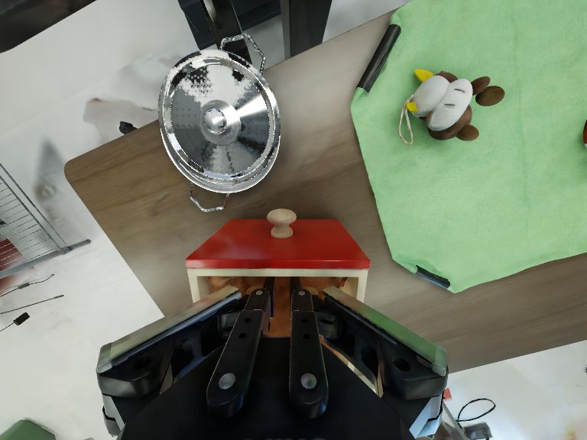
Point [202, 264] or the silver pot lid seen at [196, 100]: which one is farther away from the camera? The silver pot lid seen at [196, 100]
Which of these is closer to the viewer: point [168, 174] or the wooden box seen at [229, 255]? The wooden box seen at [229, 255]
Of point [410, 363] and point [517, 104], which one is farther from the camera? Point [517, 104]
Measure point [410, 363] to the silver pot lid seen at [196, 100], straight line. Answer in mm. 205 millimeters
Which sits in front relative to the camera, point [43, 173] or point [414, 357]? Point [414, 357]
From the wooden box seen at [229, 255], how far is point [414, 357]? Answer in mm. 103 millimeters
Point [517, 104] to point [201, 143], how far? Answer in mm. 291 millimeters
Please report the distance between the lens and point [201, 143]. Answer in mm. 156 millimeters
